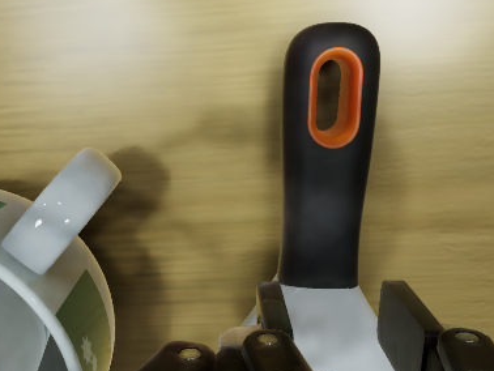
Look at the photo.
1. find the forward offset of the point at <234, 141> from the fingertips along the gripper's pointing direction
about 77mm
2. find the forward offset of the point at <315, 299> from the fingertips along the gripper's pointing direction
about 47mm
3. find the forward offset of the point at <207, 24> from the fingertips along the gripper's pointing direction
about 77mm
4. Which horizontal and vertical shift centers the end effector on the point at <207, 24>?
40mm left, 90mm up
5. Where does the point at <234, 141> lie vertically with respect to the gripper's line of approach, according to the wrist camera?
43mm up
6. Is the point at <234, 141> left or right of the robot hand?
left
